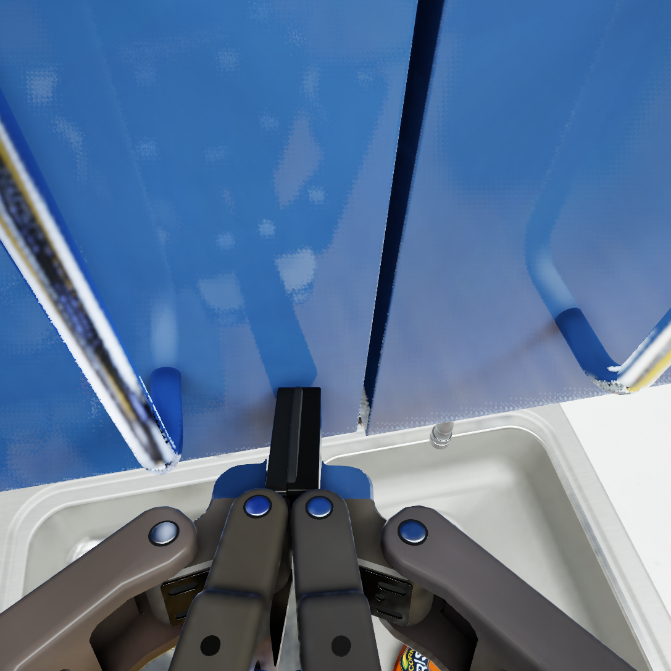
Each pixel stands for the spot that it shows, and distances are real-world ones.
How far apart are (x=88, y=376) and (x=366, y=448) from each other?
739 millimetres

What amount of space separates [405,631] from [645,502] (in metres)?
0.789

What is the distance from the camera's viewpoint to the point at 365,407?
178 millimetres

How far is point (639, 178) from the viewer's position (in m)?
0.111

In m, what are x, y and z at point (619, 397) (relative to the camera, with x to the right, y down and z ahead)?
(0.448, 0.098, 0.858)

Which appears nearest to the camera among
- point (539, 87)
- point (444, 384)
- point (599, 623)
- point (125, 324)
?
point (539, 87)

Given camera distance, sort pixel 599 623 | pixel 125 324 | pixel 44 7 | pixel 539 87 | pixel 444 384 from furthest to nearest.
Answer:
pixel 599 623, pixel 444 384, pixel 125 324, pixel 539 87, pixel 44 7

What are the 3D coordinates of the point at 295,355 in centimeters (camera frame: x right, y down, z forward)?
(-1.0, 0.5, 13.8)

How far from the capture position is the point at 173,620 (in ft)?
0.353

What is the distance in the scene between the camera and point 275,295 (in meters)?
0.118

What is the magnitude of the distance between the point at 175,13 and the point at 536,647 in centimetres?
10.6

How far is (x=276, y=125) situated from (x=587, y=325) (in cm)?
10.0

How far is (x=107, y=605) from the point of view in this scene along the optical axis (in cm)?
9.3

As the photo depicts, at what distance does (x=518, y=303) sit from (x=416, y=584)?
0.074 m

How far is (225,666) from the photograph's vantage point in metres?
0.079

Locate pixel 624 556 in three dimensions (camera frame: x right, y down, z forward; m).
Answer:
(0.376, 0.287, 0.709)

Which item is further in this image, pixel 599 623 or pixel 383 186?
pixel 599 623

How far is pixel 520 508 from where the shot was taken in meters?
0.866

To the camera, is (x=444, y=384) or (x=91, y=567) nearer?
(x=91, y=567)

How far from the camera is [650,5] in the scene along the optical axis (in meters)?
0.082

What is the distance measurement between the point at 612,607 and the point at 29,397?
2.589 feet

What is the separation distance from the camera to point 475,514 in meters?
0.868

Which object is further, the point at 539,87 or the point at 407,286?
the point at 407,286
